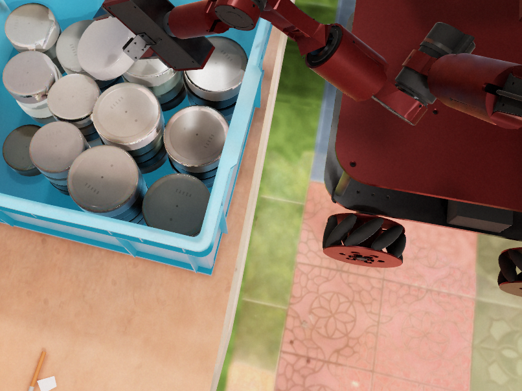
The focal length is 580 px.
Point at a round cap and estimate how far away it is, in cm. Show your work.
Location: (136, 122)
Endpoints: (112, 85), (143, 146)
Apparent size = sqrt((143 - 112)^2 + (146 - 85)^2) = 68 px
Actual size ≈ 11.9 cm
Depth = focal length * actual size / apparent size = 580 * 11.9 / 68 = 101.5 cm
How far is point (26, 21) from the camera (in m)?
1.09
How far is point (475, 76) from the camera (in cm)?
68.6
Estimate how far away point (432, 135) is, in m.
1.12
